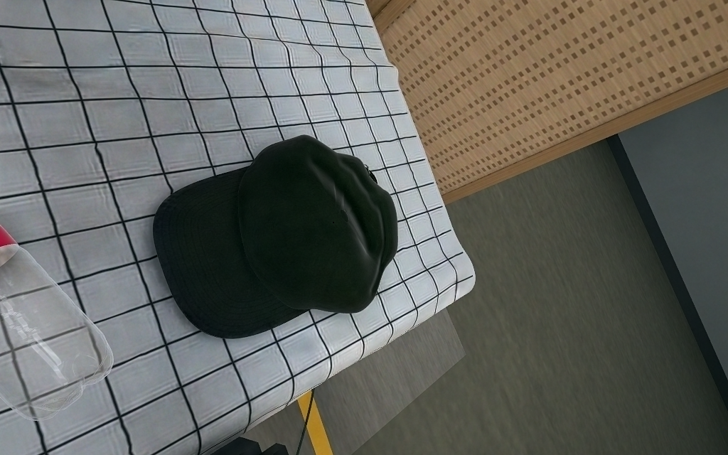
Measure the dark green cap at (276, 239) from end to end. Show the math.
Real span ≈ 26.0 cm
Opposite edges: (164, 274), (394, 204)
Span in pixels = sqrt((394 - 164)^2 + (274 - 204)^2) = 240 px
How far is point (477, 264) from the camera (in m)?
1.82
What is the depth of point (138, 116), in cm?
39.4
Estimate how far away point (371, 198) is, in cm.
48.4
